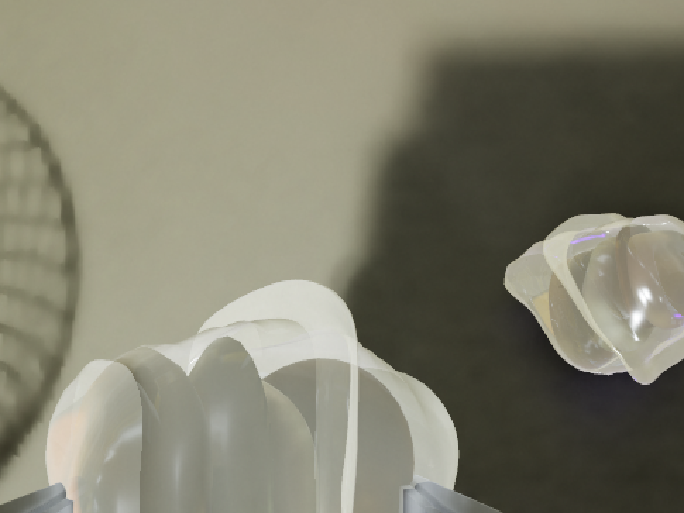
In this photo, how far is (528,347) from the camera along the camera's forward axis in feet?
0.79

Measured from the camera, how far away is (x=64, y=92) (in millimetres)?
273

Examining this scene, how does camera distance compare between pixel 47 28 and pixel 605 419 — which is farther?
pixel 47 28

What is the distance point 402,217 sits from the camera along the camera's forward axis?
9.93 inches

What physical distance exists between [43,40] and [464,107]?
128 mm

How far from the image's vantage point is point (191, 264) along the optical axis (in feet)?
0.83

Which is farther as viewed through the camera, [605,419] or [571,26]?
[571,26]

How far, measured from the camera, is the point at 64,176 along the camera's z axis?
0.27 m

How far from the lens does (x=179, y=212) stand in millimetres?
258

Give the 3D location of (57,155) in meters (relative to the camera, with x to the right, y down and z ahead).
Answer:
(-0.082, -0.029, 0.267)

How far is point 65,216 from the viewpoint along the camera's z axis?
10.28 inches

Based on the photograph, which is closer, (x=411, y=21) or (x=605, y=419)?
(x=605, y=419)

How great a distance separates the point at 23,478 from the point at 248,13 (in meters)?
0.14

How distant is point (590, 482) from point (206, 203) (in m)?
0.12

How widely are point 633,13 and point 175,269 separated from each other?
14.3 centimetres

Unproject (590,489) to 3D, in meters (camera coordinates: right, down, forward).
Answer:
(0.057, 0.054, 0.228)

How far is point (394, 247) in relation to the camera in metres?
0.25
